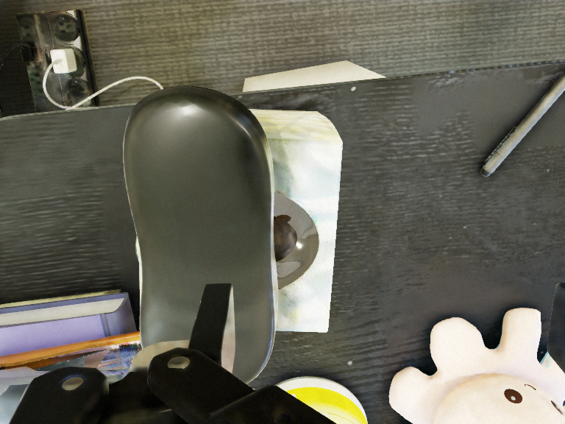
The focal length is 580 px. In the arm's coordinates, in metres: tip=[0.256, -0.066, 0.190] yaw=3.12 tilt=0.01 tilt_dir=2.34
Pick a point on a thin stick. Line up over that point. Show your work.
Thin stick: at (536, 111)
Going straight down, the gripper lands at: (329, 167)
Error right in the image ≈ 0.166 m
Error up in the image ≈ 0.013 m
Image right, in the arm's axes = (cos(yaw), sin(yaw)) = (cos(3.12), sin(3.12)) = (-1.000, 0.022)
Image up, in the arm's axes = (-sin(yaw), cos(yaw)) = (-0.022, -1.000)
Move = error right × image right + error up × image up = 0.166 × (-1.000, 0.022) + 0.013 × (-0.022, -1.000) = (-0.166, -0.009) m
New position = tip + move = (0.256, -0.066) + (-0.166, -0.009) = (0.090, -0.075) m
Distance to move = √((-0.166)² + (-0.009)²) = 0.166 m
Lined up before the move (within 0.02 m)? 0.166 ≥ 0.02, so no
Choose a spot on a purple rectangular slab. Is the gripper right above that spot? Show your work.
Purple rectangular slab: at (70, 327)
Going straight down, the gripper lands at: (329, 167)
Error right in the image ≈ -0.180 m
Error up in the image ≈ -0.139 m
Image right, in the arm's axes = (cos(yaw), sin(yaw)) = (cos(3.12), sin(3.12)) = (-1.000, 0.022)
Image up, in the arm's axes = (-sin(yaw), cos(yaw)) = (-0.022, -1.000)
Move = error right × image right + error up × image up = -0.180 × (-1.000, 0.022) + (-0.139) × (-0.022, -1.000) = (0.183, 0.135) m
New position = tip + move = (0.256, -0.066) + (0.183, 0.135) = (0.439, 0.069) m
Distance to move = √(0.183² + 0.135²) = 0.227 m
Lined up (within 0.02 m)? 0.227 ≥ 0.02, so no
